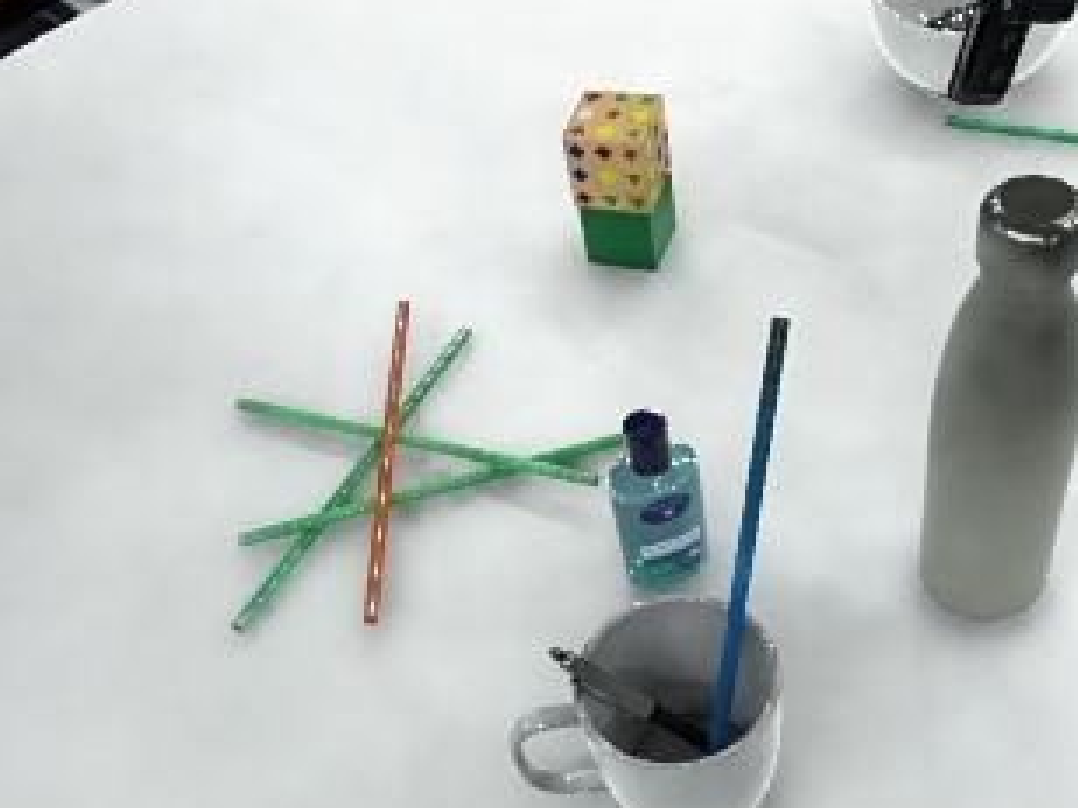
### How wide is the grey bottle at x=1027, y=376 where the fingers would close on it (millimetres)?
68 mm

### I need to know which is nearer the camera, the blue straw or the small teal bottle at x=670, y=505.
The blue straw.

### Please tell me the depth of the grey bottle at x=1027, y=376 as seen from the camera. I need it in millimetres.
It's about 563 mm away.

